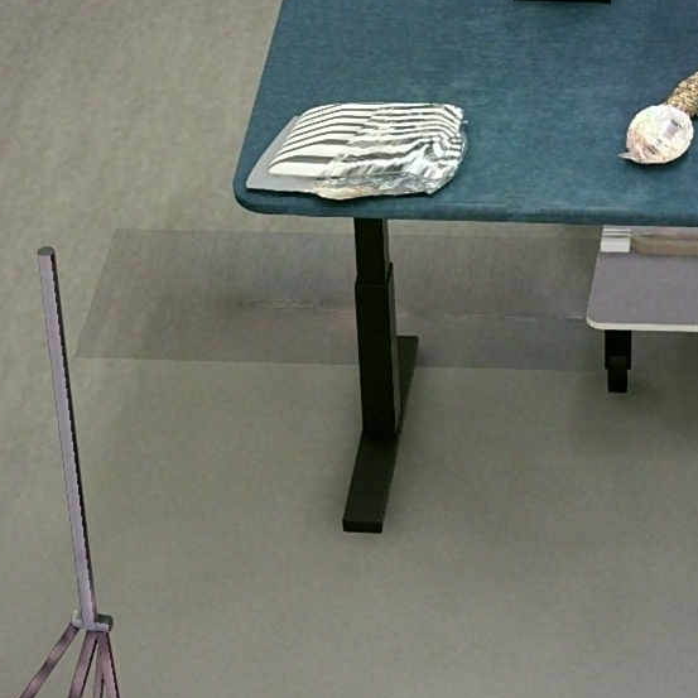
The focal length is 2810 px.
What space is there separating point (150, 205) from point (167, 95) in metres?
0.45

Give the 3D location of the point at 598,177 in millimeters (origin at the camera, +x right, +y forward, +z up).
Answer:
(396, 4444, 272)

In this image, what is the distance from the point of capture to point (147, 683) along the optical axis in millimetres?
4635

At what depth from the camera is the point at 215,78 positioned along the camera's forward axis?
6231mm

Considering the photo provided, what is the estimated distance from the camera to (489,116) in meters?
4.61

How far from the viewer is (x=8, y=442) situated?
5187mm

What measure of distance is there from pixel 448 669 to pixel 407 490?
480mm

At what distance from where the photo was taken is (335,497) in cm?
500.6

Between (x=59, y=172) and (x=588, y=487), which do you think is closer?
(x=588, y=487)

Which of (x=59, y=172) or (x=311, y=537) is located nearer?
(x=311, y=537)

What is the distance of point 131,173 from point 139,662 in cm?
153.7

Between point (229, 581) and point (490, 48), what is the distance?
1.02m

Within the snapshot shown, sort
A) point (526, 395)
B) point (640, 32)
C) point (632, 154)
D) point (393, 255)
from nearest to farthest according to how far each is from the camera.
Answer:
point (632, 154) < point (640, 32) < point (526, 395) < point (393, 255)

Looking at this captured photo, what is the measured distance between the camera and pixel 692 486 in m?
4.98

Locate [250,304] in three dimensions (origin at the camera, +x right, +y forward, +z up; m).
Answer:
(-0.193, 5.509, 0.087)

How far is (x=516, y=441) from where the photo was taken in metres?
5.11

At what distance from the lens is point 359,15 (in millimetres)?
4909
